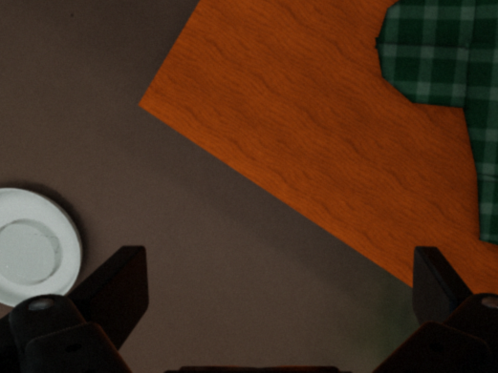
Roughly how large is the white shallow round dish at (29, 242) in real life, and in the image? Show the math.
Physical span ≈ 10.1 cm
Edge pixels: (1, 227), (51, 276)
Span in the image = √((51 − 1)² + (276 − 227)²) = 70 px
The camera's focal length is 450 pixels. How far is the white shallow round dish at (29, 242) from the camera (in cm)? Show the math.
Depth = focal length × physical span ÷ span in the image = 450 × 10.1 ÷ 70 = 64.9 cm
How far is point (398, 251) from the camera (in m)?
0.55
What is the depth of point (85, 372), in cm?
7.0
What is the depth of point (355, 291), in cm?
66.5
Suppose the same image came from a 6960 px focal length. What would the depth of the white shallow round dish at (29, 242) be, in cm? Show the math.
Depth = focal length × physical span ÷ span in the image = 6960 × 10.1 ÷ 70 = 1004.2 cm
